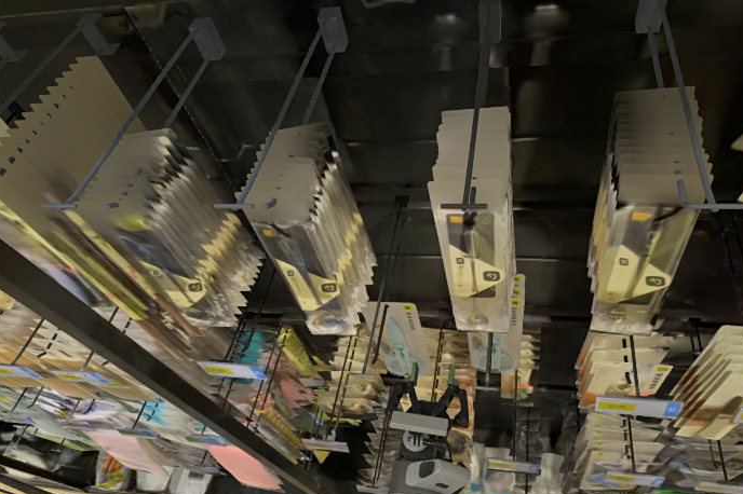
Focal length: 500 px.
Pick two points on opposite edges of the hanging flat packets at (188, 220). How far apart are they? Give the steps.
Actual span ≈ 14.3 cm
Opposite edges: (139, 272), (218, 191)
Span in pixels = √((218 − 139)² + (272 − 191)²) = 113 px
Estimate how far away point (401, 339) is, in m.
0.883
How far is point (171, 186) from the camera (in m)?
0.584
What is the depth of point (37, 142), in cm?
59.0
